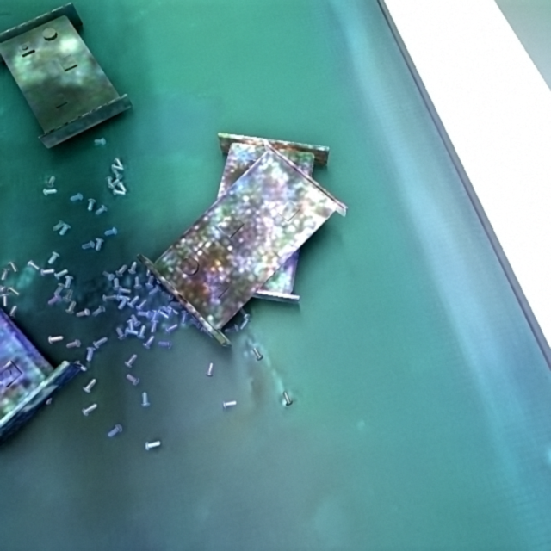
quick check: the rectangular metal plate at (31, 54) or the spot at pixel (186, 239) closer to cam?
spot at pixel (186, 239)

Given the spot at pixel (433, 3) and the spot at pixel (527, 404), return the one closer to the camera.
spot at pixel (527, 404)

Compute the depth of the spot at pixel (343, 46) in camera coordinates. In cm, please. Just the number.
19.0

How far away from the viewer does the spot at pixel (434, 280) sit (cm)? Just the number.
15.0

